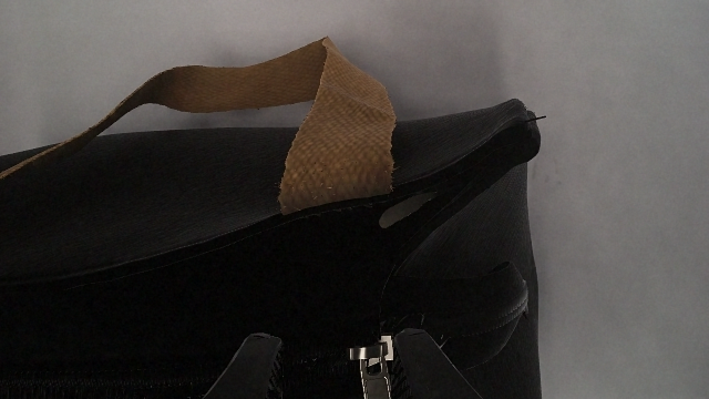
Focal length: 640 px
Let me know the depth of the surface at [398, 131].
a. 38.3 in
b. 3.8 in
c. 8.1 in
d. 17.7 in
-> c
Which one is closer to the lens, the surface at [468, 98] or the surface at [13, 347], in this image?
a. the surface at [13, 347]
b. the surface at [468, 98]
-> a
How far from the camera would you say the surface at [145, 130] is?
a. 13.7 in
b. 5.6 in
c. 8.7 in
-> a
